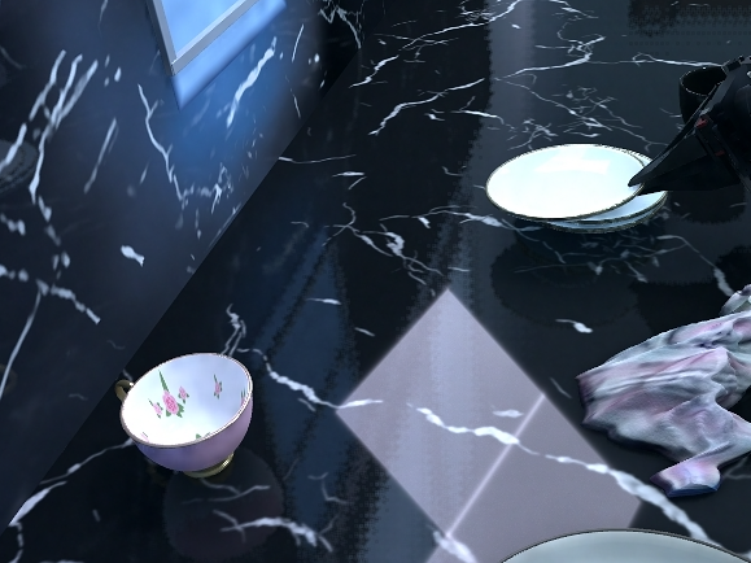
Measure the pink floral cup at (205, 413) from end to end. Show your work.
Physical size: about 8.9 cm
Endpoints: (124, 429), (252, 405)
Size in pixels = sqrt((252 - 124)^2 + (429 - 405)^2) = 130 px
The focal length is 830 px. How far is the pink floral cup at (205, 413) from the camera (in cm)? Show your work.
Depth = focal length * physical size / size in pixels = 830 * 8.9 / 130 = 56.8 cm
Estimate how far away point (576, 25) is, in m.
1.236
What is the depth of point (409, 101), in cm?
109.9
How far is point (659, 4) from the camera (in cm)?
125.5
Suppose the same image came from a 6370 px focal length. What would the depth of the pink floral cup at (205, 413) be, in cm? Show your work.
Depth = focal length * physical size / size in pixels = 6370 * 8.9 / 130 = 436.1 cm
